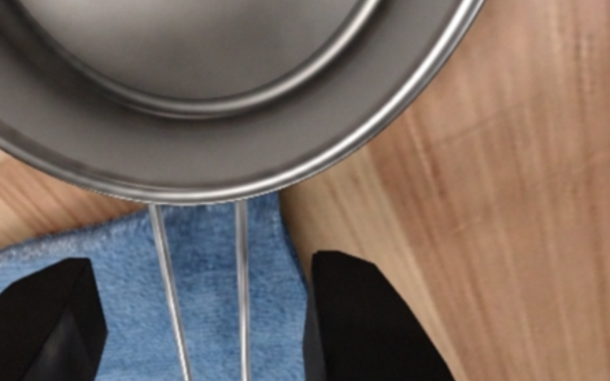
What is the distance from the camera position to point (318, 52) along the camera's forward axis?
9.5 centimetres

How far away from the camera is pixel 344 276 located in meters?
0.07

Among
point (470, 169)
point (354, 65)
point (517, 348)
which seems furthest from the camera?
point (517, 348)

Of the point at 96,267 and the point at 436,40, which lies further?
the point at 96,267

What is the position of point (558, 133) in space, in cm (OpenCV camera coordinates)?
(6.1, -1.4, 11.4)

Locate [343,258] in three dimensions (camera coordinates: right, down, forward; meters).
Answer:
(0.007, 0.012, 0.079)

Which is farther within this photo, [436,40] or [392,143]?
[392,143]

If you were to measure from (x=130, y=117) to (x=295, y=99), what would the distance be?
1.46 inches

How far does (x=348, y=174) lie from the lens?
11.3 cm

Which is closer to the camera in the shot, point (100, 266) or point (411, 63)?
point (411, 63)

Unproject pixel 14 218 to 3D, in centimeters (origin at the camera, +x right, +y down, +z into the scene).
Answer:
(-7.9, 0.8, 10.8)

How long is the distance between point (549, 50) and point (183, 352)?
0.11 m

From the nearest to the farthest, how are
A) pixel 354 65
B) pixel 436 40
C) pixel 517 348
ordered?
1. pixel 436 40
2. pixel 354 65
3. pixel 517 348

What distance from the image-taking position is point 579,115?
112mm

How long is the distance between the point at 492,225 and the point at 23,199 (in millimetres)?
128

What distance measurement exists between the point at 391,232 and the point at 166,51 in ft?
0.25

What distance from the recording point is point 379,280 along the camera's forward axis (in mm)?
74

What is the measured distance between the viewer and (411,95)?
7.3cm

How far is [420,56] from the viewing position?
0.235 ft

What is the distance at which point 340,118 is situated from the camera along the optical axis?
0.08 metres

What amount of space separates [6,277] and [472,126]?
129 millimetres

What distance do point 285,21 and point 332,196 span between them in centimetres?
4.6

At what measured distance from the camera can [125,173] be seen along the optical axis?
77mm
